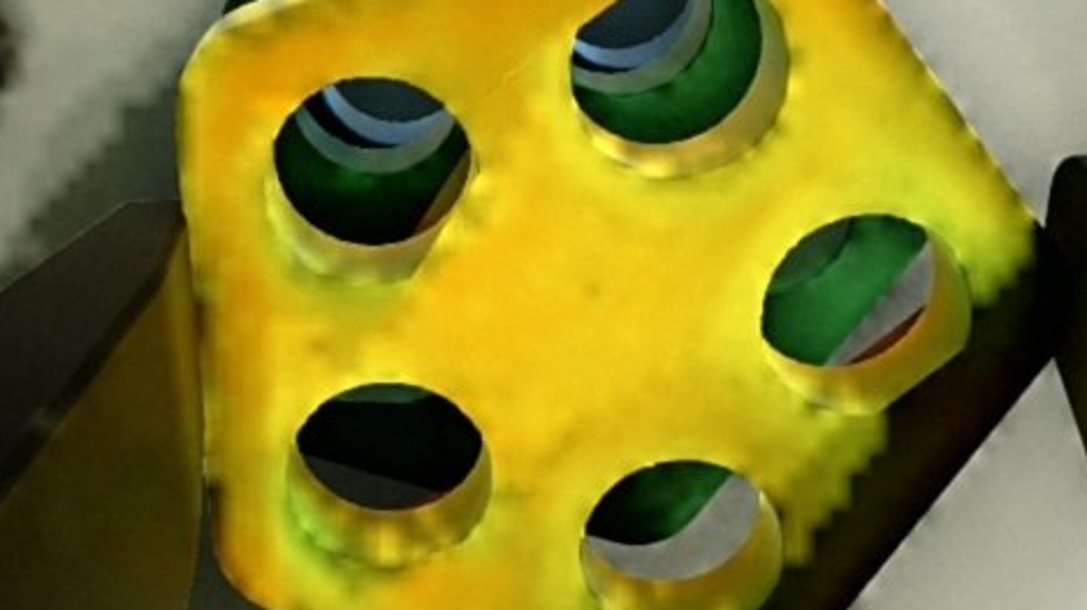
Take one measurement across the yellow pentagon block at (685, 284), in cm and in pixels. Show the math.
Physical size ≈ 4.9 cm
Edge pixels: (206, 469), (998, 165)
Size in pixels = sqrt((998 - 206)^2 + (469 - 165)^2) = 848 px
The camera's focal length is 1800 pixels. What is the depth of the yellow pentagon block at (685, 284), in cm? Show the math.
Depth = focal length * physical size / size in pixels = 1800 * 4.9 / 848 = 10.4 cm
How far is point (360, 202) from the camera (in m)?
0.13
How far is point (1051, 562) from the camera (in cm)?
15.5
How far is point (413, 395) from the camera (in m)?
0.14
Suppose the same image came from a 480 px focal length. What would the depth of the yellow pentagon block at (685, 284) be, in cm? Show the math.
Depth = focal length * physical size / size in pixels = 480 * 4.9 / 848 = 2.8 cm
